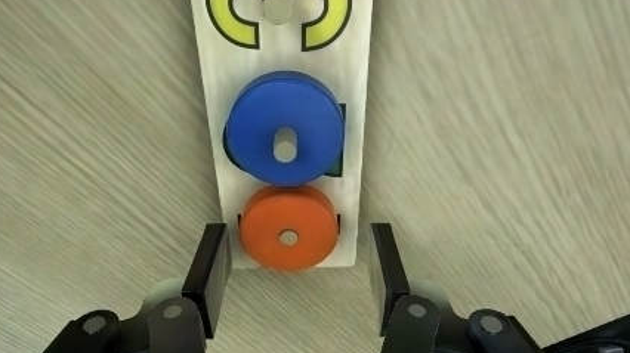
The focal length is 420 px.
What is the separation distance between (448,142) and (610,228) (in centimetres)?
9.1

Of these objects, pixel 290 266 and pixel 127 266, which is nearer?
pixel 290 266

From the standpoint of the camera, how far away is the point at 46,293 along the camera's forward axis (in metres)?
0.20

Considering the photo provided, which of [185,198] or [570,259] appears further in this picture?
[570,259]

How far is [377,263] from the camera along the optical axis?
138mm

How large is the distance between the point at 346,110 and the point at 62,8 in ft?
0.32

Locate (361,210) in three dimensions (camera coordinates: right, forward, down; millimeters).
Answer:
(20, 179, 15)

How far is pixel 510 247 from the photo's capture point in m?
0.19

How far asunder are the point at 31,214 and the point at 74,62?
7.3 cm

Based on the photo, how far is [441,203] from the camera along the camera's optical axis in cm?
17.8

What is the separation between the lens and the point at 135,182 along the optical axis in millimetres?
169

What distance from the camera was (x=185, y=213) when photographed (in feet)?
0.58

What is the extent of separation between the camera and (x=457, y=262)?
0.644ft

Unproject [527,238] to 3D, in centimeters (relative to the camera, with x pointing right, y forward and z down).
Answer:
(9.5, 19.0, 2.8)

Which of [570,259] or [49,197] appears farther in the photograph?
[570,259]

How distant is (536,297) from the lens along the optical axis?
0.21 meters

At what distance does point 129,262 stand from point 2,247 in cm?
5.4
